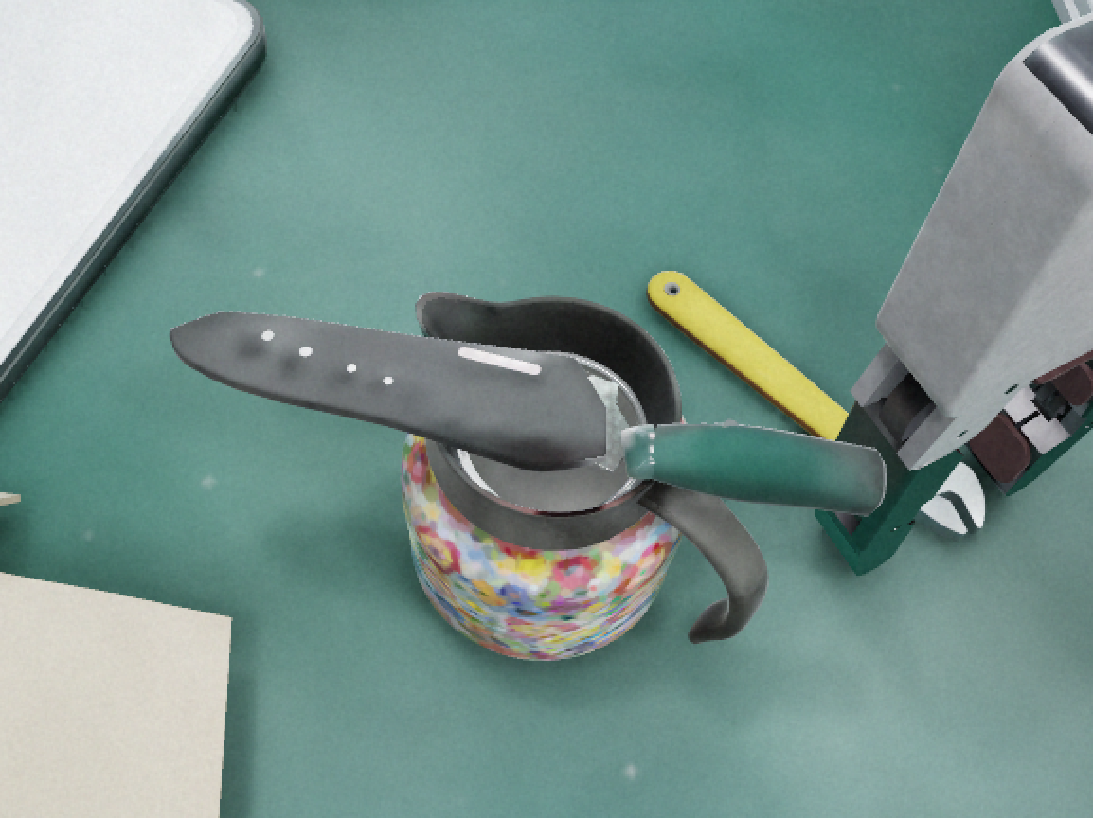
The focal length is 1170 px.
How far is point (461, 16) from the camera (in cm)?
68.5
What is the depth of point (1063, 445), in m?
0.517
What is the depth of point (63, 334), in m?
0.566
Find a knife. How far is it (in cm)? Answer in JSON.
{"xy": [504, 400], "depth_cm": 40.7}
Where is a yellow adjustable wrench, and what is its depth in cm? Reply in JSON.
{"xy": [802, 408], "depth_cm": 56.7}
